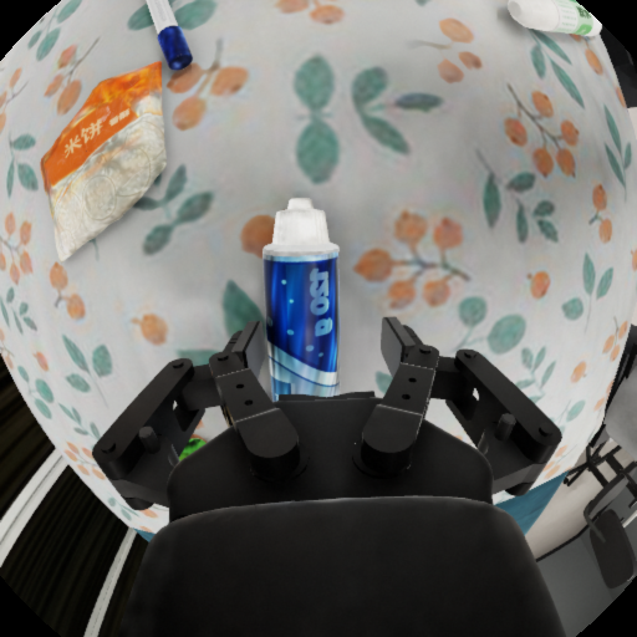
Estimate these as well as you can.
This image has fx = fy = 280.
What's the distance from the claw tips to the point at x=351, y=339? Tell me briefly. About 2.8cm.
If you want to line up with the point at x=281, y=14, is it a left or a right move? Tell me briefly. Easy: left.
Tell me the distance from the viewpoint to the point at x=564, y=218. Tell me briefly. Its depth is about 14.2cm.
